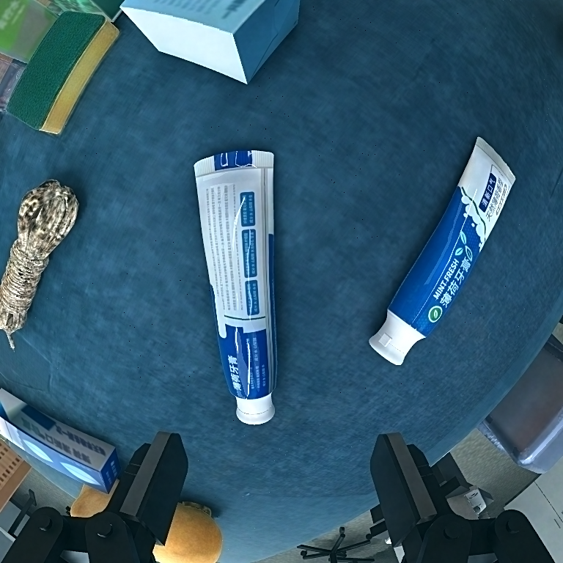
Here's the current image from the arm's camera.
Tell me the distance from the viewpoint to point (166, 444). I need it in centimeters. It's about 7.4 cm away.
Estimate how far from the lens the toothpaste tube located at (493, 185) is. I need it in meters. The depth is 0.162 m.
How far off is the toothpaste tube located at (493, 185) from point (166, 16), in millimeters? 245 mm
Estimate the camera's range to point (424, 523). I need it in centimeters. Looks like 4.7 cm.
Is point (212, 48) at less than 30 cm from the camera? yes
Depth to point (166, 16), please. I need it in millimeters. About 92 mm.
